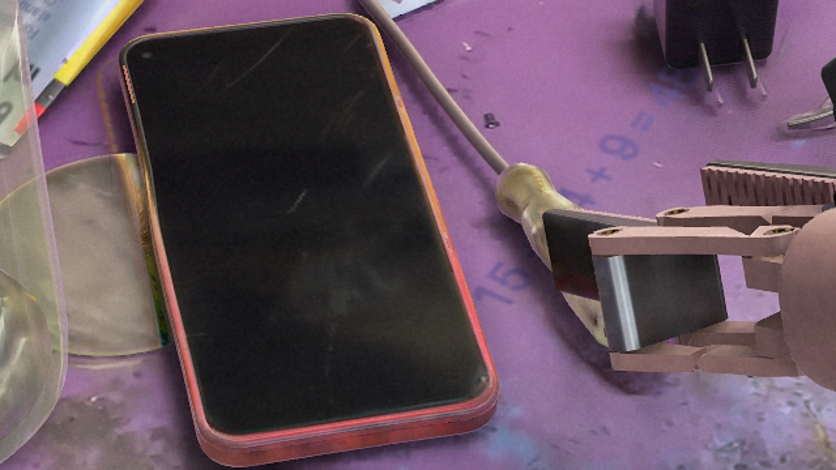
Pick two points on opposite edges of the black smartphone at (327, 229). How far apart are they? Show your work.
Physical size ≈ 7.9 cm
Edge pixels: (157, 266), (438, 205)
Size in pixels = sqrt((438 - 157)^2 + (266 - 205)^2) = 288 px
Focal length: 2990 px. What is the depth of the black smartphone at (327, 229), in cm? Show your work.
Depth = focal length * physical size / size in pixels = 2990 * 7.9 / 288 = 82.0 cm
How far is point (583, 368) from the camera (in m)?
0.778
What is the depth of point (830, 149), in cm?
83.9
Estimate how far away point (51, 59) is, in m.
0.862
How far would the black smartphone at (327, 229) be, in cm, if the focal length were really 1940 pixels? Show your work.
Depth = focal length * physical size / size in pixels = 1940 * 7.9 / 288 = 53.2 cm
